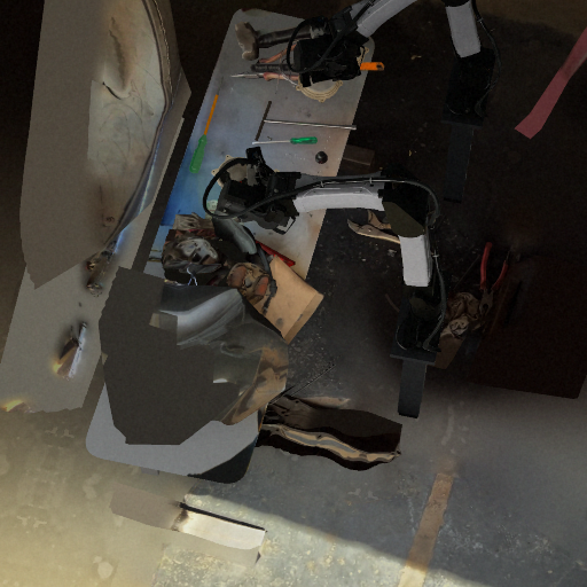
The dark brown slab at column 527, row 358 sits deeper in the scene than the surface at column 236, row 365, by 0.6 m.
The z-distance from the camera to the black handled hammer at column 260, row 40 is 3.7 m.
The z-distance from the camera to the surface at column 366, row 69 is 3.7 m.
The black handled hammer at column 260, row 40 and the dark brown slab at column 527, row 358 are 1.0 m apart.
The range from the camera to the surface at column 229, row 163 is 3.1 m.
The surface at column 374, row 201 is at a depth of 3.0 m.
